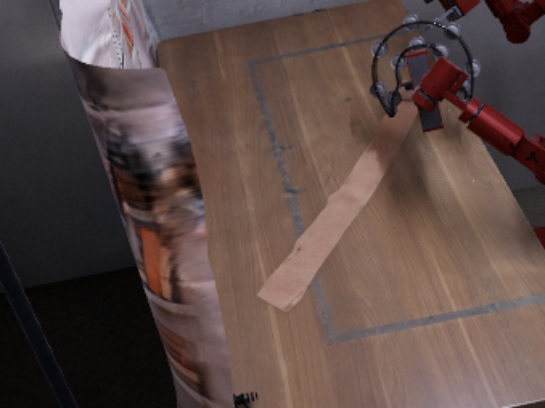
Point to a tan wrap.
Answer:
(376, 159)

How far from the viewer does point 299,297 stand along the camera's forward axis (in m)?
1.73

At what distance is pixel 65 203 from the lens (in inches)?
114.66

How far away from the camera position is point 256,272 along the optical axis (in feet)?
5.90

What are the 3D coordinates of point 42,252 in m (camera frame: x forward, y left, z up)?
(3.033, 0.802, -0.170)

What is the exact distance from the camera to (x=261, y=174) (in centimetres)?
203.8

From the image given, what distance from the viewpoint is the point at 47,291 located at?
3094 millimetres

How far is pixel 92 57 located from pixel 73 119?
67.44 inches

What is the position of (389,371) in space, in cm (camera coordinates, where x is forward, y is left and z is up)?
(156.3, -21.2, -30.2)

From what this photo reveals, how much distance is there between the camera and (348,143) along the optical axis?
6.827 feet

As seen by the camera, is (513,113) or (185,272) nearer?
(185,272)

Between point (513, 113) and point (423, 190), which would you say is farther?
point (513, 113)

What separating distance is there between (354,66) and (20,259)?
1.43 meters

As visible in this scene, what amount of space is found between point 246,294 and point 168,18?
110.6 centimetres

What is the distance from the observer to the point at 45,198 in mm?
2889

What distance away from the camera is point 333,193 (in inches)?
76.72

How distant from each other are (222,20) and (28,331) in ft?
5.21

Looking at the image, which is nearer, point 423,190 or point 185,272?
point 185,272
